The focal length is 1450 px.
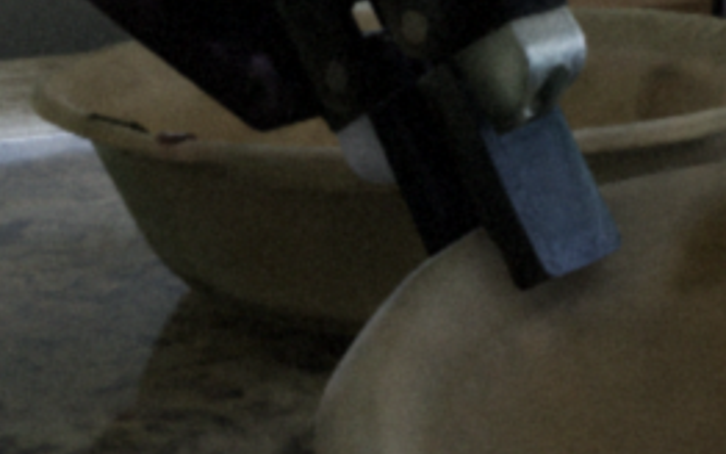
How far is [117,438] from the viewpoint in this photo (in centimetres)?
30.8

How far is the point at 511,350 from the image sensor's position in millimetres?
220

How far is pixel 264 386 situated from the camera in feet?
1.10

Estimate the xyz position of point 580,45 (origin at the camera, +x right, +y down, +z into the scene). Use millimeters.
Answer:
(33, -28, 229)

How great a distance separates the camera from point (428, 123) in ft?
0.78

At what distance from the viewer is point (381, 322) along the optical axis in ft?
0.65

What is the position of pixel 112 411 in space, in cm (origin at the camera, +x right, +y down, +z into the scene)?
(-5.7, 4.2, 32.3)

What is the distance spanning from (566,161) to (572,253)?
16 millimetres

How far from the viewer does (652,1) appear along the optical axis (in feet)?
7.02

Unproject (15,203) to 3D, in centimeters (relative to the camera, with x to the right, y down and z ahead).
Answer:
(-12.2, -0.8, 50.1)

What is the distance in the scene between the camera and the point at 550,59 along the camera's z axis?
8.79 inches

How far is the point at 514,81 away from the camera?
22.2 cm

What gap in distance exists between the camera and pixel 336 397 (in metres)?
0.18
